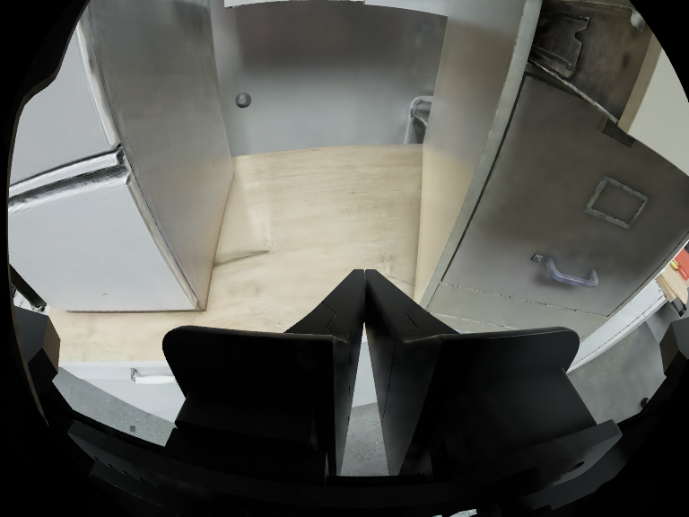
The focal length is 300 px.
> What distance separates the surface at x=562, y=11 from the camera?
0.12 m
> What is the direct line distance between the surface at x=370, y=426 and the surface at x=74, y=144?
1.34 m
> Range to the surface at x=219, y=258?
0.59 m
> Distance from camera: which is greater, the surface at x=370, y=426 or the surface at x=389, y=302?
The surface at x=370, y=426
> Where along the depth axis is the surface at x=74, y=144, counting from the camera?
0.20 m
